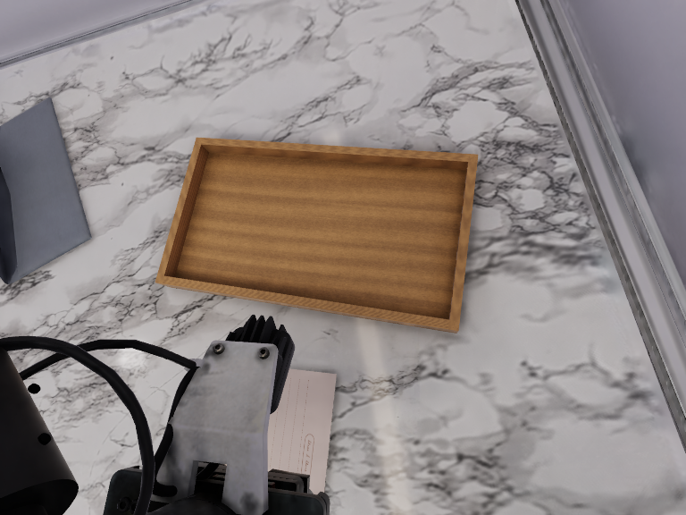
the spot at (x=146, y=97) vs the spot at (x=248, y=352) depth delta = 292 mm
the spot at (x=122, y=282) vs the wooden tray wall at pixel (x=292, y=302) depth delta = 70 mm
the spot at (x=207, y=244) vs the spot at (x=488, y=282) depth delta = 57 mm
